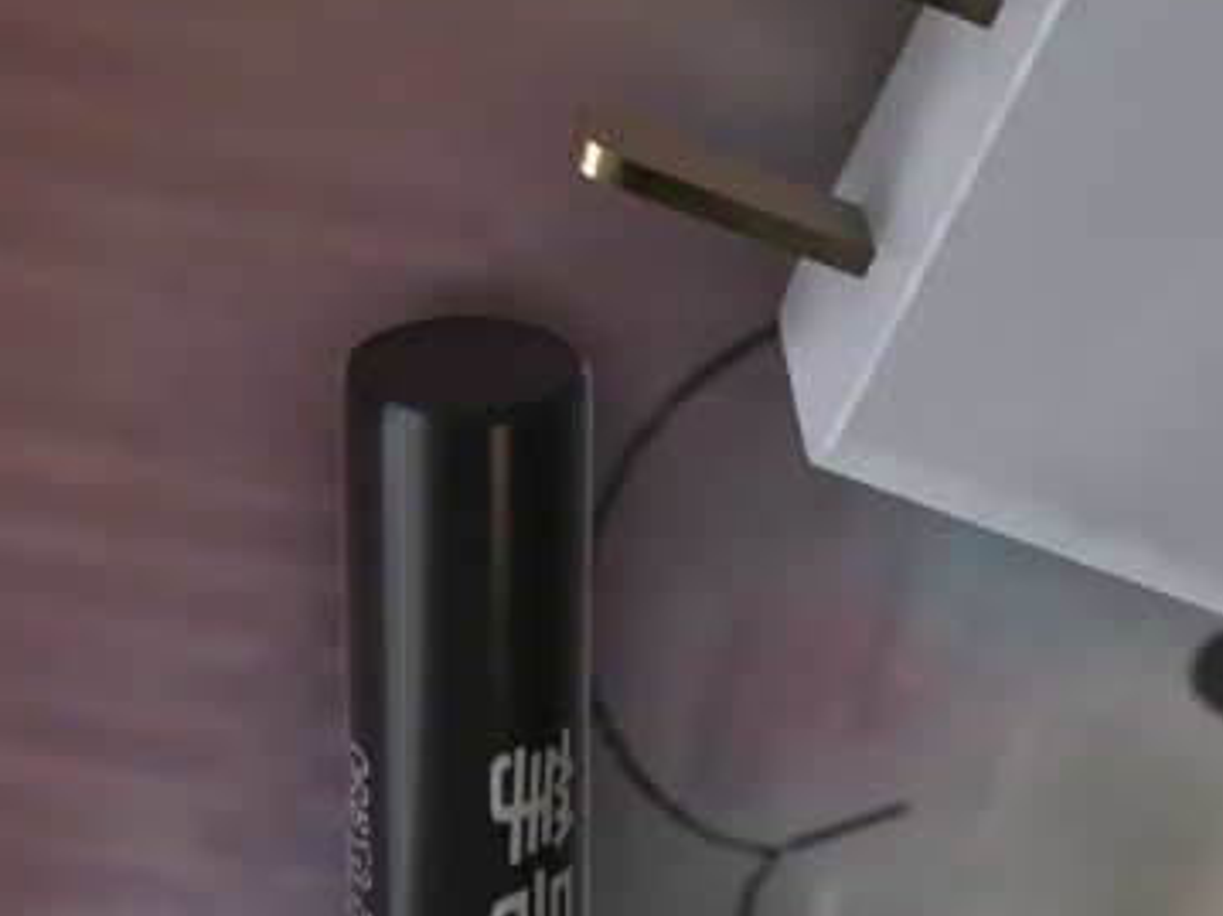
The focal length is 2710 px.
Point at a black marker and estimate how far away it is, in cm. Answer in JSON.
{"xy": [492, 481], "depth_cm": 13.7}
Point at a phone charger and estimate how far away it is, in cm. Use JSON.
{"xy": [1163, 100], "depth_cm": 11.8}
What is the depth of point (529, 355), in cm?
14.1
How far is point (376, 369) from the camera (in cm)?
14.0
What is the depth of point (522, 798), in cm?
14.6
